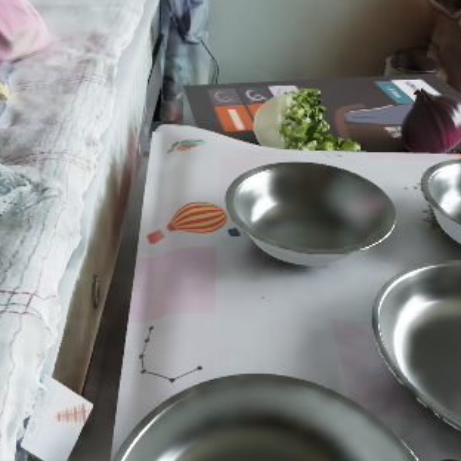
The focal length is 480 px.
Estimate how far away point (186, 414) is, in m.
0.313
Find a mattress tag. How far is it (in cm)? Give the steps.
Position in the image: (50, 418)
Endpoints: (36, 459), (69, 389)
Size in pixels = sqrt((69 - 36)^2 + (459 - 389)^2) = 77 px
True size ≈ 5.3 cm
Distance from the camera = focal length * true size / size in pixels = 480 * 5.3 / 77 = 33.0 cm
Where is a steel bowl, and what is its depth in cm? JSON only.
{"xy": [318, 228], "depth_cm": 50.3}
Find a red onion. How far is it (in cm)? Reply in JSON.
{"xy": [421, 132], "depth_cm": 69.1}
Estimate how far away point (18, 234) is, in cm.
38.5
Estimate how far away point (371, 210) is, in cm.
47.6
